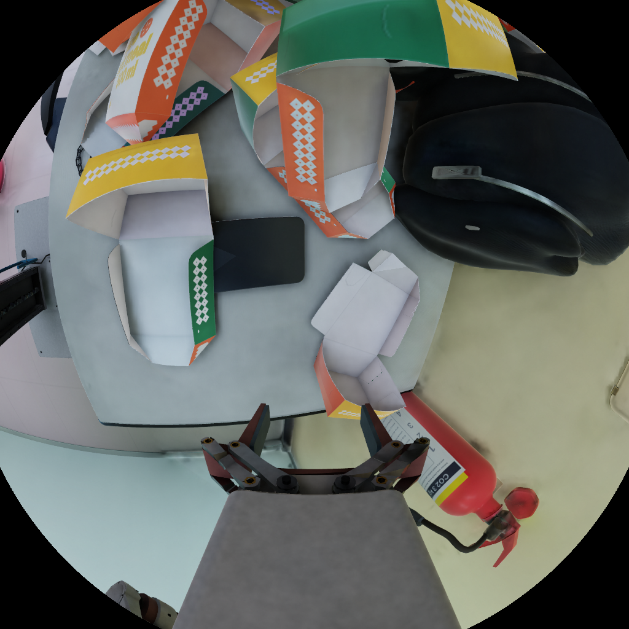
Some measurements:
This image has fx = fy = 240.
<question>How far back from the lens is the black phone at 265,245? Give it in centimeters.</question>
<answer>23.8 cm</answer>
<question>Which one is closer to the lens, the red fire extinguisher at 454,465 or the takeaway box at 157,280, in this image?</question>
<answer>the takeaway box</answer>
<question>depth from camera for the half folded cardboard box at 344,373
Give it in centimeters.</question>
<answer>36.1 cm</answer>
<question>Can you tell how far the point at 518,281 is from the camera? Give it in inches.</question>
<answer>11.3 in</answer>
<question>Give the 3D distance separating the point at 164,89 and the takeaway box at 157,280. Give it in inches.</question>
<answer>7.0 in</answer>
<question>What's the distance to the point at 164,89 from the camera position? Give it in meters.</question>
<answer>0.084 m</answer>
